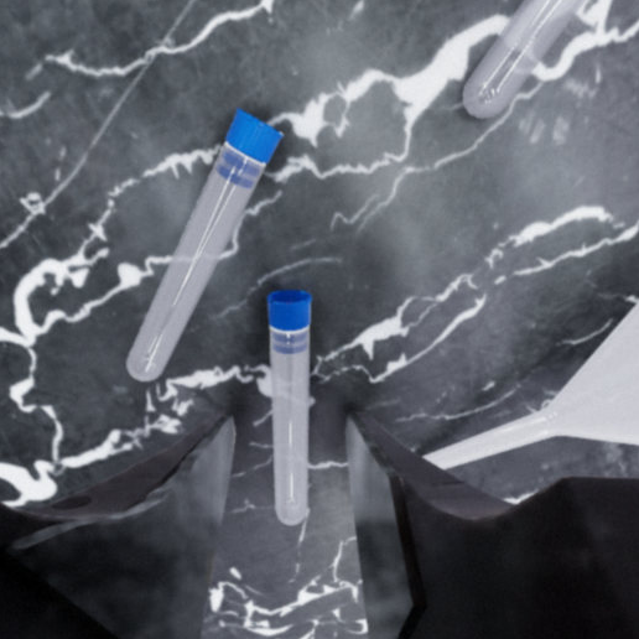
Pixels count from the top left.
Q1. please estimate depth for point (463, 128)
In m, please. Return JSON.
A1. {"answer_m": 0.122}

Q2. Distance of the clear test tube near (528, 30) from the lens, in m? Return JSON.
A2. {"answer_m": 0.104}

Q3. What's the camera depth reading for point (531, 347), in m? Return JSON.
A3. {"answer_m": 0.147}

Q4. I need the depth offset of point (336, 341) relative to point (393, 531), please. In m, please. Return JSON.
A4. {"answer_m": 0.061}

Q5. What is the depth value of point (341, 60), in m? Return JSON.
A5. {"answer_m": 0.116}

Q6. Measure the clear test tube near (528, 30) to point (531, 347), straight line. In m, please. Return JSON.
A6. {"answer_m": 0.089}

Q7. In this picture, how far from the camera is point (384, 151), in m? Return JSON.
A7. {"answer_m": 0.124}

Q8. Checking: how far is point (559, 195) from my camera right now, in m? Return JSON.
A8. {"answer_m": 0.129}

